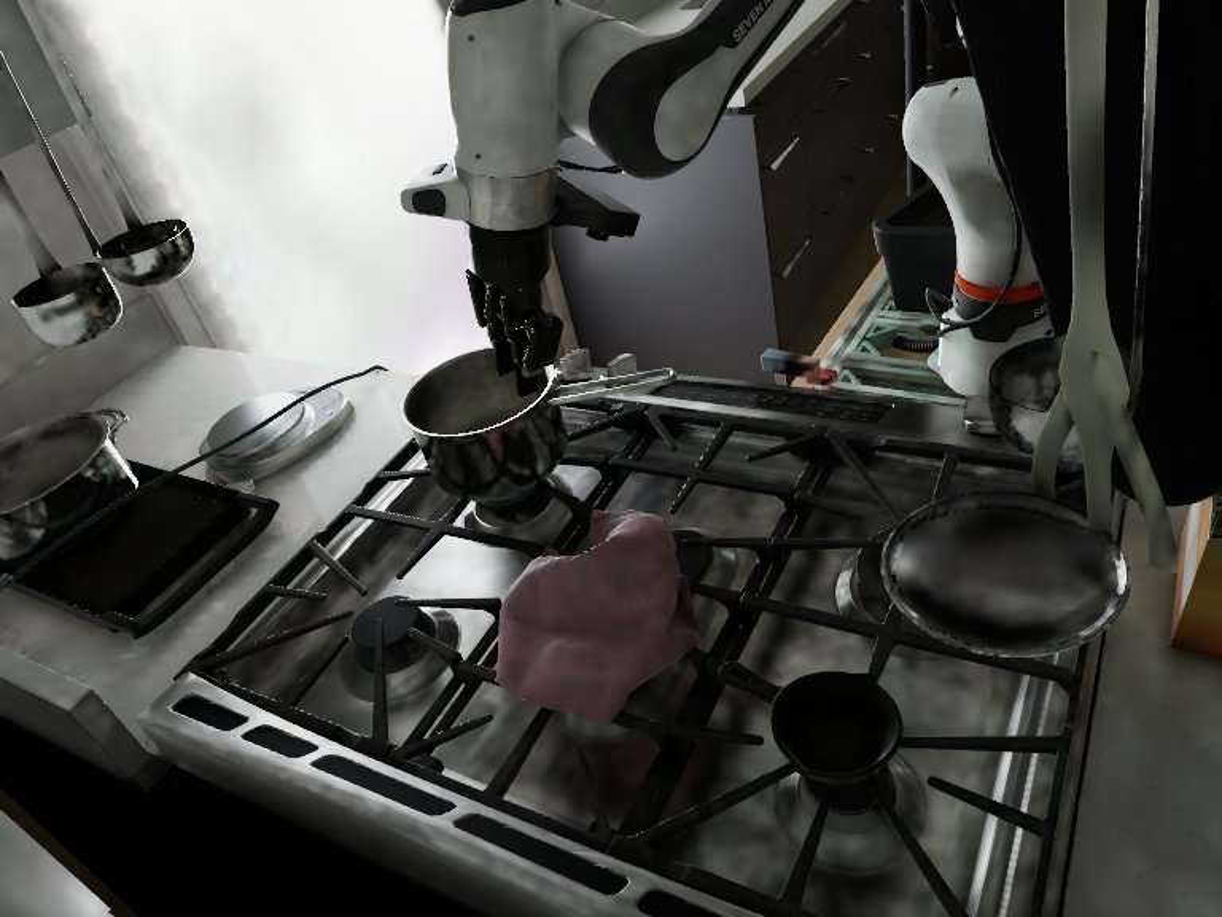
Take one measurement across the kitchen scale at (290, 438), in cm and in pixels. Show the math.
Actual size ≈ 20.0 cm
Opposite edges: (221, 477), (350, 400)
Size in the image = √((350 - 221)² + (477 - 400)²) = 150 px
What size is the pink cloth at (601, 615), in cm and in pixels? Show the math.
Actual size ≈ 19.5 cm
Opposite edges: (515, 695), (676, 547)
Size in the image = √((676 - 515)² + (695 - 547)²) = 219 px
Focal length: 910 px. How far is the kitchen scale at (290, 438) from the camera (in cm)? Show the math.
Distance from the camera = focal length · actual size / size in the image = 910 · 20.0 / 150 = 121.3 cm
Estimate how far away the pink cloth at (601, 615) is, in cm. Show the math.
Distance from the camera = focal length · actual size / size in the image = 910 · 19.5 / 219 = 81.0 cm
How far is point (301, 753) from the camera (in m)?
0.755
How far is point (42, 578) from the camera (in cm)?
111.2
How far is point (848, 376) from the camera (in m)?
1.340
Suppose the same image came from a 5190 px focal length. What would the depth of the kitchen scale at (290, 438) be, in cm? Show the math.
Distance from the camera = focal length · actual size / size in the image = 5190 · 20.0 / 150 = 692.0 cm
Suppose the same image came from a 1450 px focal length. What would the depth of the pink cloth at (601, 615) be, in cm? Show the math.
Distance from the camera = focal length · actual size / size in the image = 1450 · 19.5 / 219 = 129.1 cm
